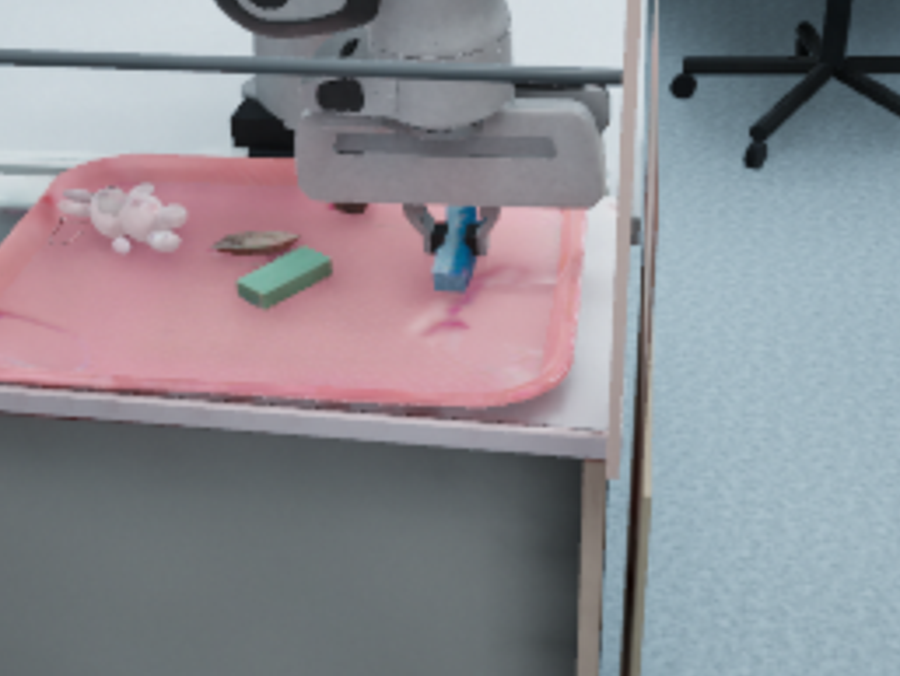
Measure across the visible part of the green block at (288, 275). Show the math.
Actual size ≈ 6.7 cm
Endpoints: (245, 297), (328, 256)
Size in the image = √((328 - 245)² + (297 - 256)²) = 93 px
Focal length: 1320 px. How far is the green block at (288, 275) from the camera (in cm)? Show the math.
Distance from the camera = focal length · actual size / size in the image = 1320 · 6.7 / 93 = 95.1 cm
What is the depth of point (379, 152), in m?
0.846
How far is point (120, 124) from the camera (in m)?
1.206
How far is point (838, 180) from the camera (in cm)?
259.0
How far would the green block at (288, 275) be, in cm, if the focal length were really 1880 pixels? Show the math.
Distance from the camera = focal length · actual size / size in the image = 1880 · 6.7 / 93 = 135.4 cm
